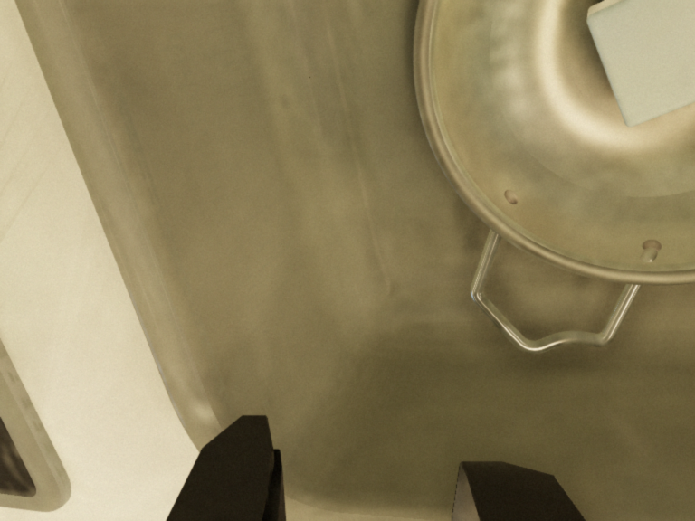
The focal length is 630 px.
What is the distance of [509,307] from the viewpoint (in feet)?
0.592

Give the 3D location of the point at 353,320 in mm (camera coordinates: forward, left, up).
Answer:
(191, -2, -18)

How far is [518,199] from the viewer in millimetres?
151

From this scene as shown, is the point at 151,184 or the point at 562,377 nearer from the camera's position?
the point at 151,184

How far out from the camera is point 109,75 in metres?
0.117

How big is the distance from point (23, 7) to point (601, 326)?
0.501 feet

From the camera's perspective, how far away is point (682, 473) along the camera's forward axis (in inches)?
5.11

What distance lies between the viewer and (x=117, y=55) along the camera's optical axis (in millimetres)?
118

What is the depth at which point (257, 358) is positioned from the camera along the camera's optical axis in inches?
6.15

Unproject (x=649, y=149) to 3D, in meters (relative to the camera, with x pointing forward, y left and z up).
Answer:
(0.152, -0.073, 0.027)

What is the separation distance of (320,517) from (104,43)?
111 mm

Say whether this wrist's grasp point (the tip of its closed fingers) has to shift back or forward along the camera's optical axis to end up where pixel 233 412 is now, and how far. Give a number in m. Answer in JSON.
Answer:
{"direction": "forward", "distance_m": 0.048}

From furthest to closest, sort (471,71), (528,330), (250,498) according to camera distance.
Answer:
1. (528,330)
2. (471,71)
3. (250,498)

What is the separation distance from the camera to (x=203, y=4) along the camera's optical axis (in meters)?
0.140

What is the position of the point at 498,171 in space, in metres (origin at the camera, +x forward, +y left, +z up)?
(0.152, -0.037, 0.022)

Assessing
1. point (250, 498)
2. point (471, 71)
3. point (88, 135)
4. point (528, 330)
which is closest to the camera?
point (250, 498)

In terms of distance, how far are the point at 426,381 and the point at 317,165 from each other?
0.221 ft

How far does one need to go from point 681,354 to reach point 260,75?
128 millimetres

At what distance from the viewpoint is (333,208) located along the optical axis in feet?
0.597

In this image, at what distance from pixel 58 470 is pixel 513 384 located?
12.9 cm

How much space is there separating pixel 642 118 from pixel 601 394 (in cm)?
6.7

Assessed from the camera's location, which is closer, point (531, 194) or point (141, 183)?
point (141, 183)

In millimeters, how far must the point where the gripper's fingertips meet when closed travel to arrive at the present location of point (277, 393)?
65

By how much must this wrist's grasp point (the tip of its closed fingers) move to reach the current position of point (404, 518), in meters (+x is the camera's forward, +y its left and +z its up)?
(0.039, -0.009, -0.023)

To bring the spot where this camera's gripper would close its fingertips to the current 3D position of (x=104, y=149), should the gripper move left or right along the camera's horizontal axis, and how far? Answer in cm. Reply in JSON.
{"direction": "left", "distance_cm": 5.0}

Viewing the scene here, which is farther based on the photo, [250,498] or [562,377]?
[562,377]

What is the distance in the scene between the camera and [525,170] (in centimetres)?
15.5
